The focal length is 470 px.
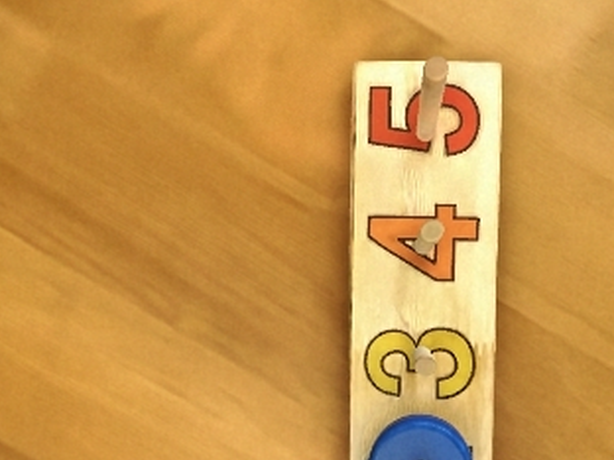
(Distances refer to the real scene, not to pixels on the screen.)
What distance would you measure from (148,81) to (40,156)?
0.173 feet

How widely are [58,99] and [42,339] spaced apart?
96 mm

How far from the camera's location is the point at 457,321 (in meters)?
0.164

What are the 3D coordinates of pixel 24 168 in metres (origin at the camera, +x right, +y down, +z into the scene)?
(-0.107, -0.021, 0.220)

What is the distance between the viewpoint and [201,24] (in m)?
0.210

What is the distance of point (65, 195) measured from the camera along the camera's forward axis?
215 millimetres

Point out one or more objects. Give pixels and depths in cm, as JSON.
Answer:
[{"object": "blue disc", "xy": [433, 449], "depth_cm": 15.2}]

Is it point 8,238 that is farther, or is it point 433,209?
point 8,238

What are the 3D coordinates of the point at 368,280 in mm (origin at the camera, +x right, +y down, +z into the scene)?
(25, 20, 173)

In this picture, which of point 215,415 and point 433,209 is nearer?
point 433,209

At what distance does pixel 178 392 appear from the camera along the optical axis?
197 mm

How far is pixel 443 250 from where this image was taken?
168 millimetres

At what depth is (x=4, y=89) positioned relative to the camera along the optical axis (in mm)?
224

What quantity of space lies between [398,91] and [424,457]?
133 millimetres

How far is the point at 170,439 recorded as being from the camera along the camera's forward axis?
19.6 cm

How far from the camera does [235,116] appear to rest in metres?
0.203

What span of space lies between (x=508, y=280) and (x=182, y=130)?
14.2 centimetres
